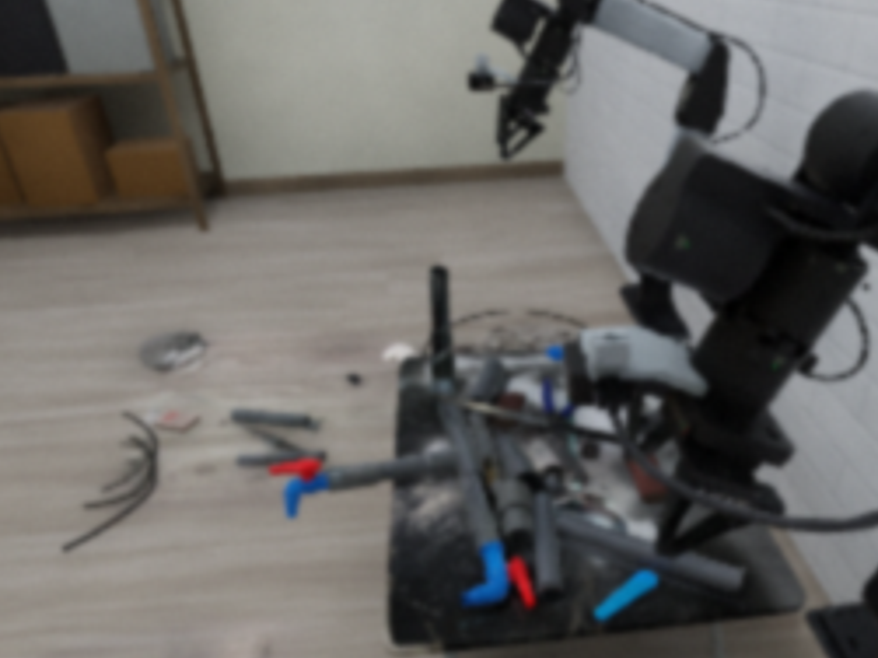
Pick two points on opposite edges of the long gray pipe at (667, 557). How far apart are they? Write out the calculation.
Physical span: about 21.3 cm
Opposite edges: (558, 521), (740, 582)
Apparent span = sqrt((740 - 558)^2 + (582 - 521)^2) = 192 px
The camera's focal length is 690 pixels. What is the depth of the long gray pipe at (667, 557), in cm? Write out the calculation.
Depth = focal length * physical span / apparent span = 690 * 21.3 / 192 = 76.5 cm
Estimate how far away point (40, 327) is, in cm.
188.4
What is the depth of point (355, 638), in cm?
102.3
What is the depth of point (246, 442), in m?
1.432
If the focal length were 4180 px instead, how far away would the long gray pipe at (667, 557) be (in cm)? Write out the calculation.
Depth = focal length * physical span / apparent span = 4180 * 21.3 / 192 = 463.7 cm
